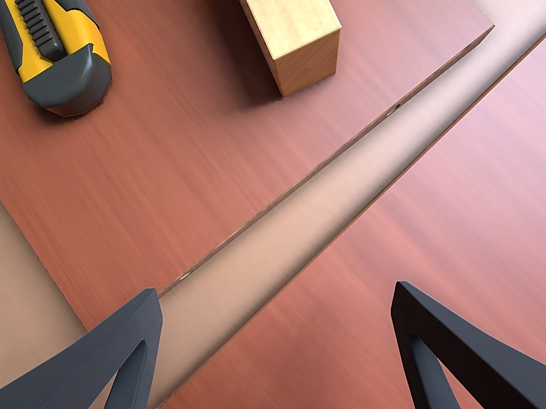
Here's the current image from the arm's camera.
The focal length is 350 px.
- camera depth of pixel (491, 117): 153 mm
- camera depth of pixel (120, 6): 178 mm
- camera depth of pixel (540, 219): 148 mm
- camera depth of pixel (126, 394): 91 mm
- camera depth of pixel (201, 90): 170 mm
- camera depth of pixel (94, 133): 176 mm
